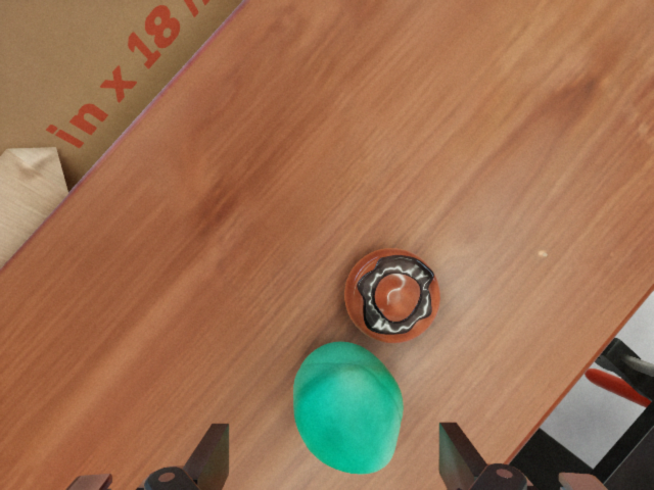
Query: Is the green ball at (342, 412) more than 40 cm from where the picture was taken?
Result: Nope.
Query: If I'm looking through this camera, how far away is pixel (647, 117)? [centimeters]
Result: Pixel (647, 117) sits about 26.5 cm away.
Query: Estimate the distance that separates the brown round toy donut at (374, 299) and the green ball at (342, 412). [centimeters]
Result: About 6.8 cm apart.
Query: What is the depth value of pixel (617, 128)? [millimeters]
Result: Depth: 265 mm.
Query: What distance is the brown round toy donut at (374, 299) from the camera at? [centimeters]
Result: 23.2 cm.
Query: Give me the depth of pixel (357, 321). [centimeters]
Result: Around 23.5 cm.
